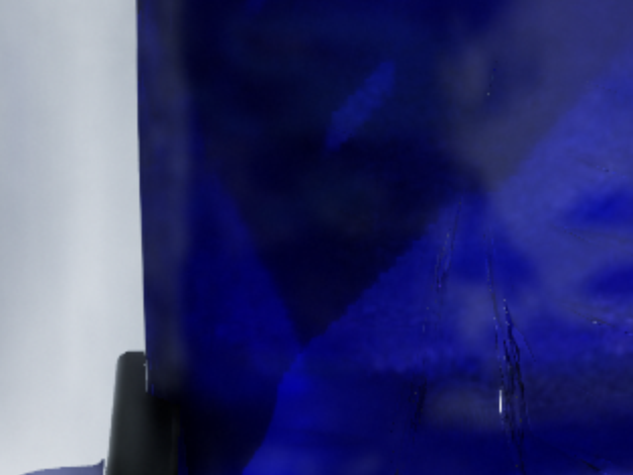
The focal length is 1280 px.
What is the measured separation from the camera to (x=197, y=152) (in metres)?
0.14

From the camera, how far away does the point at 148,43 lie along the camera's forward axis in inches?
5.27

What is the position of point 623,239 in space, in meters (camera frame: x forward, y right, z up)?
(0.142, 0.033, 0.000)

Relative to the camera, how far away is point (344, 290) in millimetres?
139

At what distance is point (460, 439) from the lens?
0.472ft

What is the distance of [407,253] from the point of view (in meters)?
0.14

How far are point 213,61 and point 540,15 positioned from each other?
0.03 meters

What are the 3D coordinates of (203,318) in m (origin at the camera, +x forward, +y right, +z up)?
(0.139, -0.012, -0.009)

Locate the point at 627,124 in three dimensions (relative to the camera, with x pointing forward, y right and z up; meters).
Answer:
(0.140, 0.033, 0.012)

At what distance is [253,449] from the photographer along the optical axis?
142mm

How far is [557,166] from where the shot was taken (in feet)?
0.46

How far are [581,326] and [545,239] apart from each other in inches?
0.42

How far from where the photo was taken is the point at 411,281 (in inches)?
5.50

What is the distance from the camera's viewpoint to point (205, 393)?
0.459 feet

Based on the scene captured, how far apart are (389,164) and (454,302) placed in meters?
0.02
